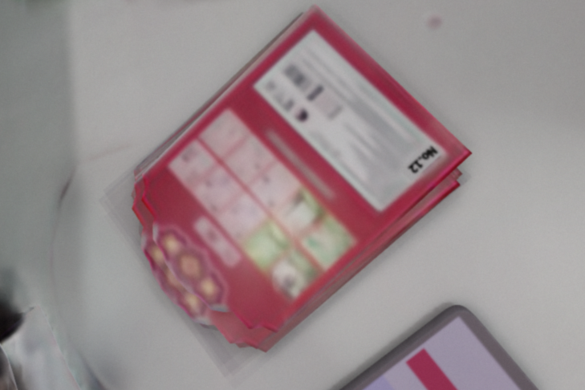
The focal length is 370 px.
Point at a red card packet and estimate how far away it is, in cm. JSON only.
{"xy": [201, 207], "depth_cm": 23.9}
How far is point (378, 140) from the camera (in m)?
0.224
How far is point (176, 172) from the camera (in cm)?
24.3
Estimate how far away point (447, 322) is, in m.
0.218
